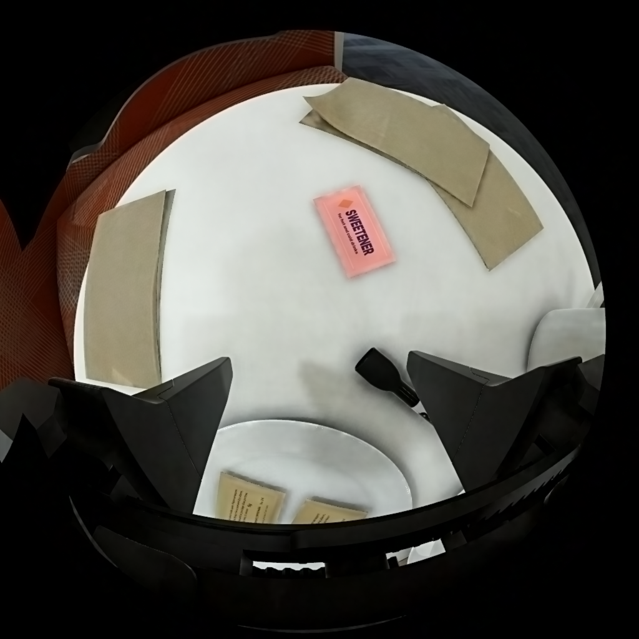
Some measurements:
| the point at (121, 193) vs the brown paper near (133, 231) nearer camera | the brown paper near (133, 231) |
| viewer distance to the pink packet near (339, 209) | 15.2cm |
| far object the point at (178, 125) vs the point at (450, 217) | the point at (178, 125) |
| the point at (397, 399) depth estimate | 14.9cm |
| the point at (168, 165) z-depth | 16.1cm |
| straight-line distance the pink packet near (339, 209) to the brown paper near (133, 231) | 17.6cm |
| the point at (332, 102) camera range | 15.4cm |
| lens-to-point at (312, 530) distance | 2.5cm |
